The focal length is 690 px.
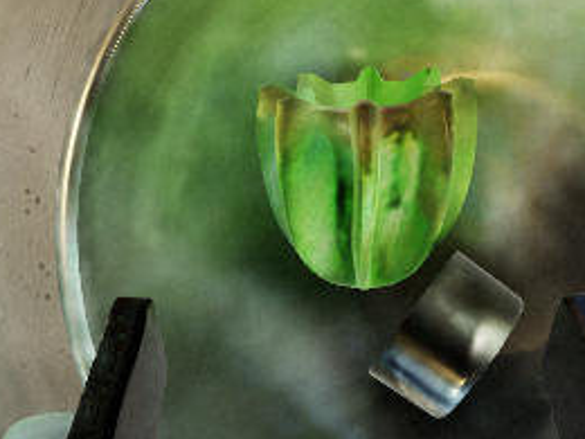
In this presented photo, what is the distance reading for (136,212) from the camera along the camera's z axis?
0.616 feet

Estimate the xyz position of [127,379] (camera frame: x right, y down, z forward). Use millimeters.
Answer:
(-26, 25, 103)

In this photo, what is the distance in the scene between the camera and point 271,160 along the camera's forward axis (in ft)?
0.613

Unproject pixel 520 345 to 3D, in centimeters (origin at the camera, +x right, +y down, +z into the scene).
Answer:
(6.9, 4.0, 20.0)

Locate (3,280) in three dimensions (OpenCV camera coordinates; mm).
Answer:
(-130, 30, 292)

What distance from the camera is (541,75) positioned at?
0.189 m

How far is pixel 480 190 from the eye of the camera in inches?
7.95

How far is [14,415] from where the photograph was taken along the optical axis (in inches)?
11.71

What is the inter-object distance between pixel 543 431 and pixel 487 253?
57mm

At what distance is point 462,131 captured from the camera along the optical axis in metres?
0.178

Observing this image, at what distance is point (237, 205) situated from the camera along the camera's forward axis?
211 mm

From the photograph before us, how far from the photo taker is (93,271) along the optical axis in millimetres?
176

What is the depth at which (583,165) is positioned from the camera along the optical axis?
0.189 m
